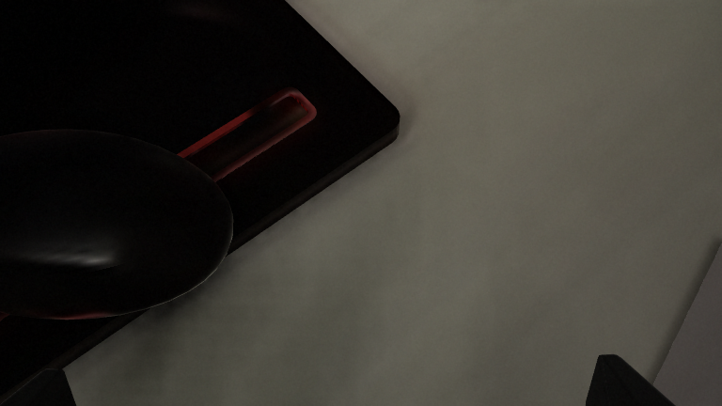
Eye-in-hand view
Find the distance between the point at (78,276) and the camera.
Around 20.3 centimetres
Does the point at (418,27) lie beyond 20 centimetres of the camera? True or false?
True
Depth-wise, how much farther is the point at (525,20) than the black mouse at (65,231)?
Around 8.4 centimetres
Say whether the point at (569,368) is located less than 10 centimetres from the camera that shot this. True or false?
False
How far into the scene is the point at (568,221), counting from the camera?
Around 24.0 centimetres
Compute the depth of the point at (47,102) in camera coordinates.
Around 25.5 centimetres
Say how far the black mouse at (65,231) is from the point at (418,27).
Around 15.4 centimetres
